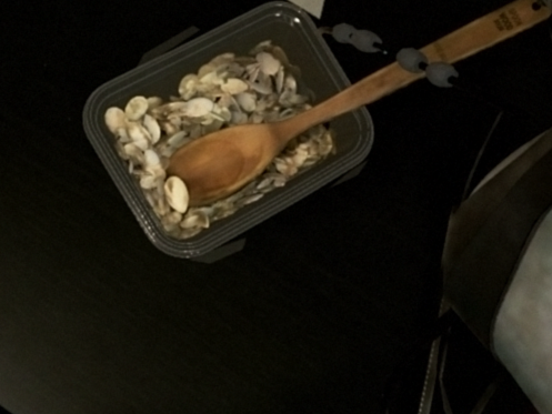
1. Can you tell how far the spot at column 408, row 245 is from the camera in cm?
56.5 cm
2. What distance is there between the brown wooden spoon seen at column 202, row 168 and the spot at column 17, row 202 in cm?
14.3 cm
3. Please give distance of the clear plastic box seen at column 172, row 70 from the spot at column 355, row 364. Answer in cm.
25.4 cm
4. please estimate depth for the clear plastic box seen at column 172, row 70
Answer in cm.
50.0 cm
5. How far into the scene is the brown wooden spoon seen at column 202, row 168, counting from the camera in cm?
51.5 cm
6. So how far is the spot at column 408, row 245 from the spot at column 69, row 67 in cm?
30.2 cm
